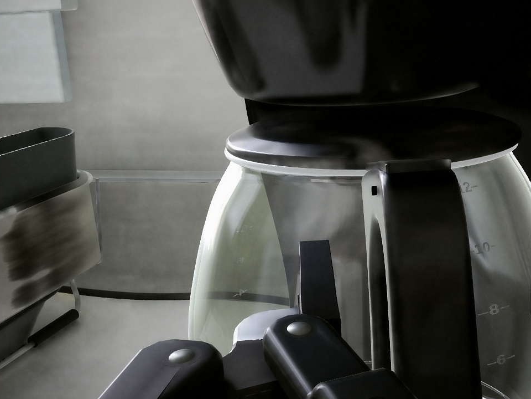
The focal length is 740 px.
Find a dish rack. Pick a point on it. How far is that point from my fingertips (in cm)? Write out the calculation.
Where the fingertips would meet: pixel (429, 271), depth ≈ 16.9 cm
Dish rack: pixel (21, 170), depth ≈ 47.9 cm
Ahead = object depth - fingertip depth = 47.9 - 16.9 = 31.0 cm
Right of the fingertips ≈ -22.3 cm
Down from the fingertips ≈ -3.5 cm
Straight-line distance = sqrt(ahead^2 + right^2 + down^2) = sqrt(31.0^2 + (-22.3)^2 + (-3.5)^2) = 38.3 cm
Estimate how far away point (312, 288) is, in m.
0.139
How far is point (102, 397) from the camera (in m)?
0.103
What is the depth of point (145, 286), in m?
0.647
